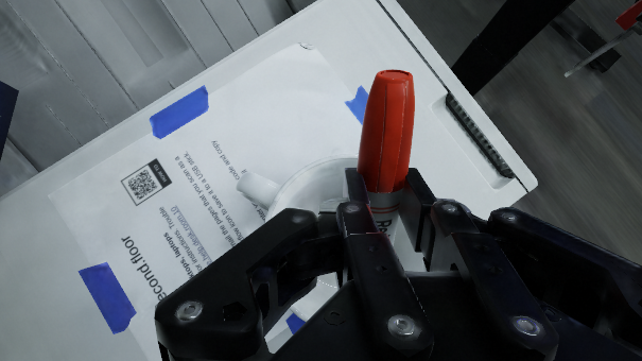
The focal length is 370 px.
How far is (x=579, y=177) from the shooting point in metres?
1.38

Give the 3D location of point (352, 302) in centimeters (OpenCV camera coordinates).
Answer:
(0.8, 3.0, 9.0)

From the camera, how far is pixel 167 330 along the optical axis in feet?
0.26

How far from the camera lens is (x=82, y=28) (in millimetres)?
404

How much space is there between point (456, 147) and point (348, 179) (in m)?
0.23

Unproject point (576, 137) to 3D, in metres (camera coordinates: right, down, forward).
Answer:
(0.978, -0.164, 1.404)

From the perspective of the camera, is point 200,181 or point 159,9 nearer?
point 200,181

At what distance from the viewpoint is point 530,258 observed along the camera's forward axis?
0.403 feet

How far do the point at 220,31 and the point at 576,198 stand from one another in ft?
4.72

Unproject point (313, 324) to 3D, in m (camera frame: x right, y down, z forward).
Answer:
(-0.002, 0.033, 0.084)

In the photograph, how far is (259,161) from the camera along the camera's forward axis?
34.4 cm

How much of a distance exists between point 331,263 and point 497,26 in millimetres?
628

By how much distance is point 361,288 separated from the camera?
0.281 ft

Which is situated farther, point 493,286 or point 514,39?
point 514,39

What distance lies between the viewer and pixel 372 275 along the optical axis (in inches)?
3.47

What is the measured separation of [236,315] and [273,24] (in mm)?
433

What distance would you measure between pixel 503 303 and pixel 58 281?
363 mm

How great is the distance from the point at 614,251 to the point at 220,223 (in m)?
1.56

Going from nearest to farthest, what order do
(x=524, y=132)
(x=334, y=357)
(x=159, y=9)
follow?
(x=334, y=357)
(x=159, y=9)
(x=524, y=132)

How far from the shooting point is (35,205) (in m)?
0.33

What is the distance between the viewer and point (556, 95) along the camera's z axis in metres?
1.43

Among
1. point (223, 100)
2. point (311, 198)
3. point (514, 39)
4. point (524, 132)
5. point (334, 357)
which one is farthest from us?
point (524, 132)
